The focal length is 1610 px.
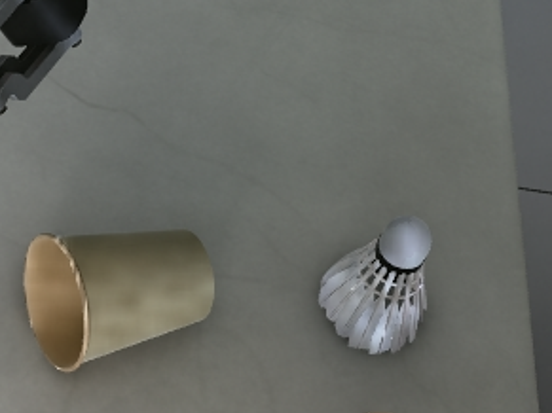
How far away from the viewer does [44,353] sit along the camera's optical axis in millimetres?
853

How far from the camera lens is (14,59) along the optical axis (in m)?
0.661

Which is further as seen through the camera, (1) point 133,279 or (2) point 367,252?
(2) point 367,252

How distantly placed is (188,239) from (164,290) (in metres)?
0.037

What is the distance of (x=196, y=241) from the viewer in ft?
2.820

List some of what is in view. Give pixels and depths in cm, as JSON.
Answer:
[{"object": "white shuttlecock", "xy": [391, 324], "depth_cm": 89.7}]

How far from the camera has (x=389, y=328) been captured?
89.9 centimetres

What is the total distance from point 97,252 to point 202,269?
0.199 ft

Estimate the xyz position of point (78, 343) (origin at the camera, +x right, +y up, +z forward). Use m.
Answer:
(-0.106, -0.074, 0.860)

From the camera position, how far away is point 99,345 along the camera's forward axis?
0.821 metres

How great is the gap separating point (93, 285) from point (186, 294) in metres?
0.058

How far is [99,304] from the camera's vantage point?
810 millimetres

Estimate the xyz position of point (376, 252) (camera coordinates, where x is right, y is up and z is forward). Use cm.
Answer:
(5.4, -2.5, 87.6)

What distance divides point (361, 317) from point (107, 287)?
155 millimetres

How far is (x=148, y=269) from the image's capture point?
832mm

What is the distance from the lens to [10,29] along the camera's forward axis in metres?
0.665
